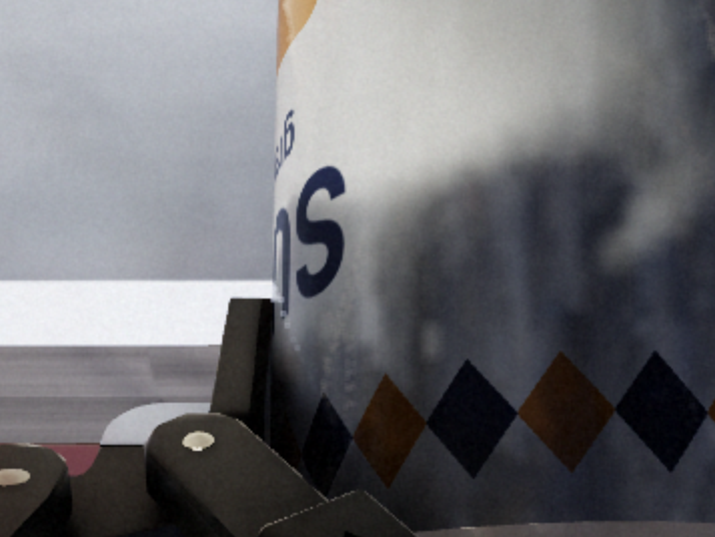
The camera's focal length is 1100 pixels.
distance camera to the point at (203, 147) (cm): 25.5
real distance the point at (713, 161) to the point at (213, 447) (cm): 6.5
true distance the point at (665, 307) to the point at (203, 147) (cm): 15.8
